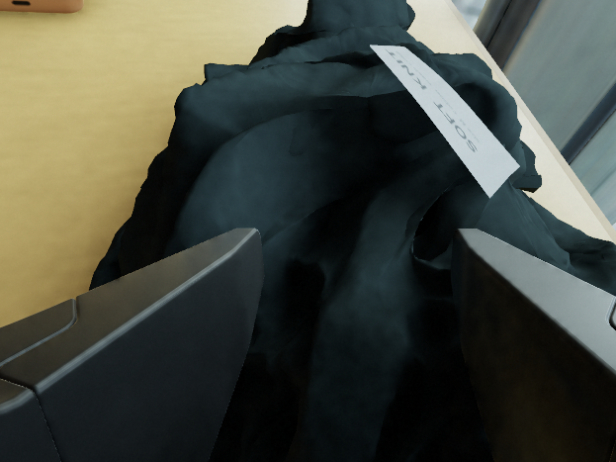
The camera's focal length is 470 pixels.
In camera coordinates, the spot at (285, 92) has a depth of 125 mm.
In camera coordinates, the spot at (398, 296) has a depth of 98 mm.
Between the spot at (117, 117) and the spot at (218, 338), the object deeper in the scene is the spot at (117, 117).
